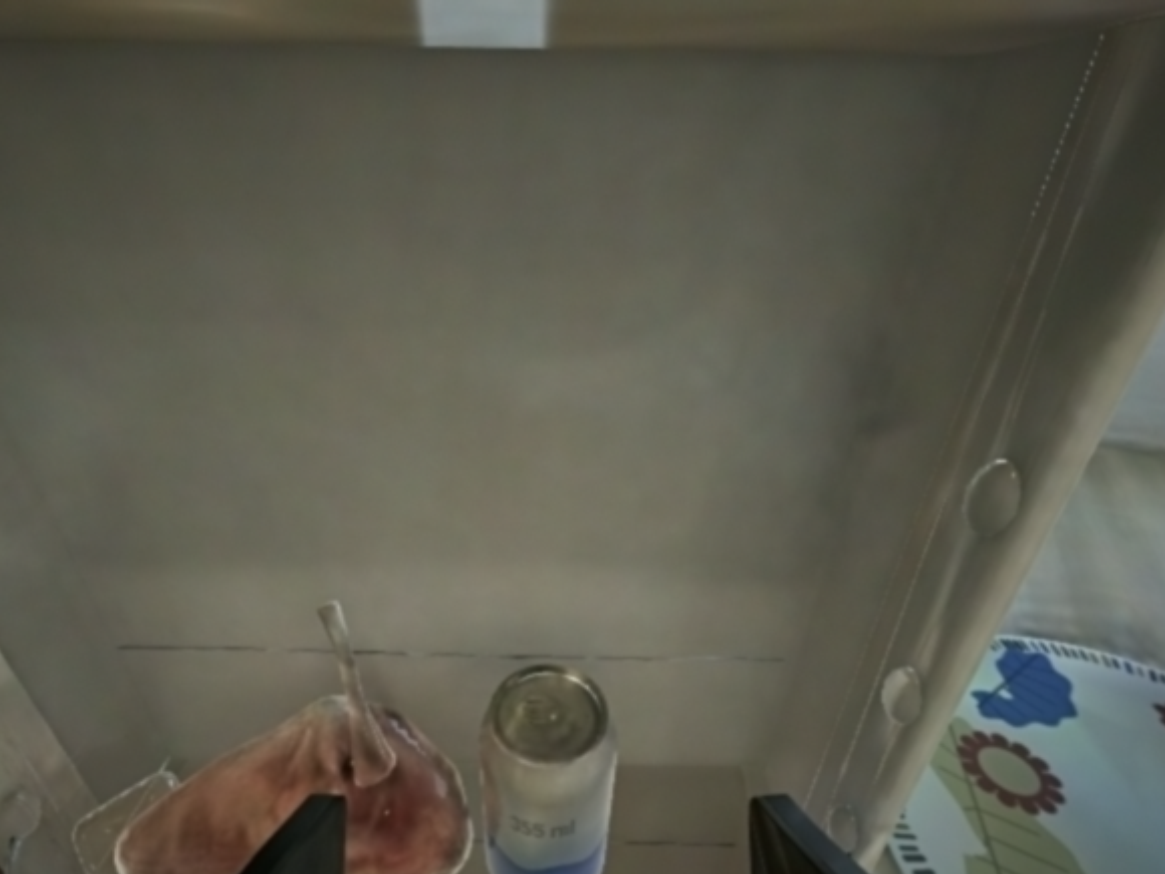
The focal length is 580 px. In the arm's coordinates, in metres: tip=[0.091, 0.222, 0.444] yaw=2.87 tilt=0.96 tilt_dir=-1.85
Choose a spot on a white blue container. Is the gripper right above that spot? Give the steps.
White blue container: pixel (529, 832)
Where the gripper would land: below the picture
Error right in the picture ≈ -0.007 m
Error up in the picture ≈ 0.069 m
Picture right, in the arm's axes = (cos(yaw), sin(yaw)) = (cos(2.87), sin(2.87)) = (-0.963, 0.268)
Picture up, in the arm's axes = (-sin(yaw), cos(yaw)) = (-0.268, -0.963)
Move = error right × picture right + error up × picture up = -0.007 × (-0.963, 0.268) + 0.069 × (-0.268, -0.963) = (-0.012, -0.068) m
New position = tip + move = (0.091, 0.222) + (-0.012, -0.068) = (0.079, 0.154) m
Length of the move = √((-0.012)² + (-0.068)²) = 0.069 m
Lined up (within 0.02 m)? 0.069 ≥ 0.02, so no
